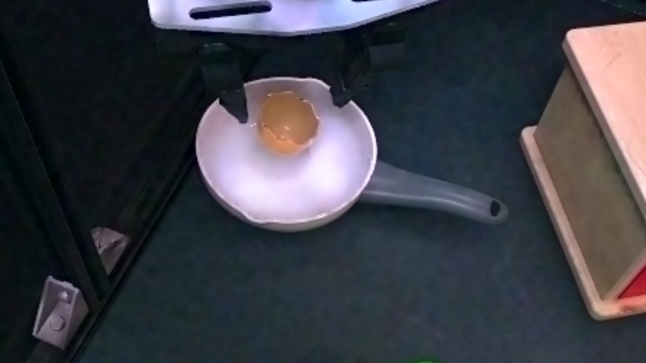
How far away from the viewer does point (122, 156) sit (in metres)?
0.483

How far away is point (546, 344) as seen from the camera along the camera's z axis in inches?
19.12

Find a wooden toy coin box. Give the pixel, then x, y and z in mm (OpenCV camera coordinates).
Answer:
(642, 219), at (177, 22, 434)

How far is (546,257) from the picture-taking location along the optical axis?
521 mm

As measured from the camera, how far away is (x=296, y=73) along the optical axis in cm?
59.5

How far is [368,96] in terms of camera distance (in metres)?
0.587

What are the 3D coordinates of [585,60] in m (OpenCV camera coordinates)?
(0.156, -0.071, 0.471)

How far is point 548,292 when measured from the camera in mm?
506

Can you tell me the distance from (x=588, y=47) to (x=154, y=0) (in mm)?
260

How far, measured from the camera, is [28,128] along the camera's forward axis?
335mm

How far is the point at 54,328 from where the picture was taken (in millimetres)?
442

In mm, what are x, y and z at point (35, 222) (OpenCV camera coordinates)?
(-138, 20, 383)

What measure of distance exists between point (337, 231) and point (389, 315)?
0.068 m
